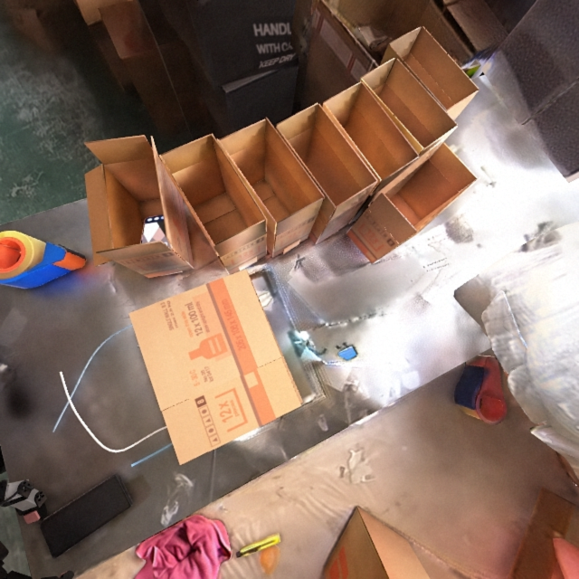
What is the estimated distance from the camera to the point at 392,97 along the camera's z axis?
0.61m

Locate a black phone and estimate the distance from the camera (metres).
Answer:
(109, 499), 0.512 metres

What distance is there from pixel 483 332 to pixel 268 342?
59.7 centimetres

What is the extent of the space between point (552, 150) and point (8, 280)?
5.034 feet

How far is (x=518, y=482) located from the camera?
64.6 centimetres

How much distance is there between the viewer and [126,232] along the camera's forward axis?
536mm

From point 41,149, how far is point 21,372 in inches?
63.76

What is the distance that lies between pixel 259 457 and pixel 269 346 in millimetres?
272

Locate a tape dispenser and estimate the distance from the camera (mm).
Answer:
(491, 406), 645 mm

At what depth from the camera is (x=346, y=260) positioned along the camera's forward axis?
2.203 feet

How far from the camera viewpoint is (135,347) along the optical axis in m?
0.58

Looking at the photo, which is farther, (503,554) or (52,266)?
(503,554)

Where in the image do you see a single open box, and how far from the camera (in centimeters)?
(388,208), 49.8 centimeters

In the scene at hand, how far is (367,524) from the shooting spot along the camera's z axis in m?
0.55

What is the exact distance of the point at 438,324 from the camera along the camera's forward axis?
0.66 metres

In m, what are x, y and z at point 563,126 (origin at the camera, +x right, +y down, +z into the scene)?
(0.832, -0.496, 0.744)

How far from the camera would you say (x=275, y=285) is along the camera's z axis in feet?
2.10

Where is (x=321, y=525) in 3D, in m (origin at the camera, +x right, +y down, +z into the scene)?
(0.077, 0.562, 0.583)

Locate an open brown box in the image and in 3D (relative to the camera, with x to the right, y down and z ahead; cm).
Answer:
(259, 142), at (-6.7, -32.7, 54.5)

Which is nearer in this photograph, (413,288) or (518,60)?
(413,288)

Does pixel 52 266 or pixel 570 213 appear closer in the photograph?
pixel 52 266
